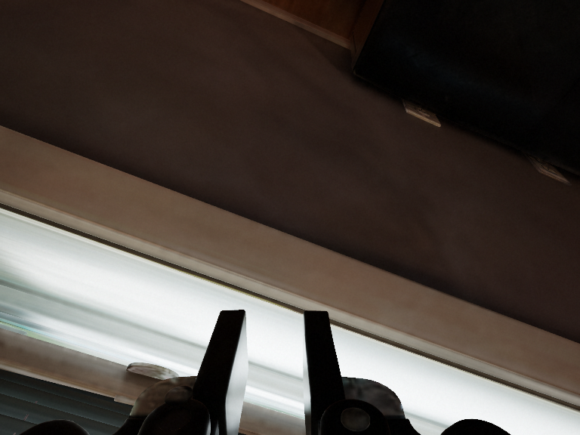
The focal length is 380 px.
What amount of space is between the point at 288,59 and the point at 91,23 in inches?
14.07

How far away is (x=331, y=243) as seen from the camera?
0.34 m

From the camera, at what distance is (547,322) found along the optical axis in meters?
0.37

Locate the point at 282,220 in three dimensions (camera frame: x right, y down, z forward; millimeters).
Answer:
(-7, 3, 339)

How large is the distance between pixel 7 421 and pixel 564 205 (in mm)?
819

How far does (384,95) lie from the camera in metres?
0.81

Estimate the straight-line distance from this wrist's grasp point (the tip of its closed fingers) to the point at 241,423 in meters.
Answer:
0.16

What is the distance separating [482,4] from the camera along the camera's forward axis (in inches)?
26.40

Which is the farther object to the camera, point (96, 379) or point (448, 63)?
point (448, 63)

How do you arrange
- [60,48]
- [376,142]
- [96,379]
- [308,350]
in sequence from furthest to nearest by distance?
[376,142], [60,48], [96,379], [308,350]

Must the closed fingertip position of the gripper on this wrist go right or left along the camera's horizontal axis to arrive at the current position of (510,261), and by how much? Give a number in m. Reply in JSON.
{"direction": "right", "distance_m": 0.260}

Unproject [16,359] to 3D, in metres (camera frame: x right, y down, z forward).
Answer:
(-0.157, 0.082, 0.219)

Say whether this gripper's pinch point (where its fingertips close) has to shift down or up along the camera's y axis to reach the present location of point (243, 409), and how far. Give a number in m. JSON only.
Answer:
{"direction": "down", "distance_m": 0.088}

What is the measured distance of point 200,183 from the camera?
33.7 cm

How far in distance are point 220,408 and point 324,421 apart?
0.02 metres

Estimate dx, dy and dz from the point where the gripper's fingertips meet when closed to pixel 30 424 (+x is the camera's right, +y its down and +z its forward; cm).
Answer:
(-13.5, 7.5, 9.3)

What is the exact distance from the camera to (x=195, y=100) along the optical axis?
45.9cm

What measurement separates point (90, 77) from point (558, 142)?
878mm

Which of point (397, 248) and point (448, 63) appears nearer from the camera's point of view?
point (397, 248)

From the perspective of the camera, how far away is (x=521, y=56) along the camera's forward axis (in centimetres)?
70.9

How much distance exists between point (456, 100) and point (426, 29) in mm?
158

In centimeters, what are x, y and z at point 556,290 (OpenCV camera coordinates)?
(30.2, 8.2, 43.1)

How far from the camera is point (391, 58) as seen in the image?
2.464 ft

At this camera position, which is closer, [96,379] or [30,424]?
[30,424]

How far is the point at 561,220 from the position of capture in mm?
622

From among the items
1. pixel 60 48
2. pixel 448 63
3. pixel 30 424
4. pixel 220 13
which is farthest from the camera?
pixel 220 13

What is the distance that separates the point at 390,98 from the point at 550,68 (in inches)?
11.49
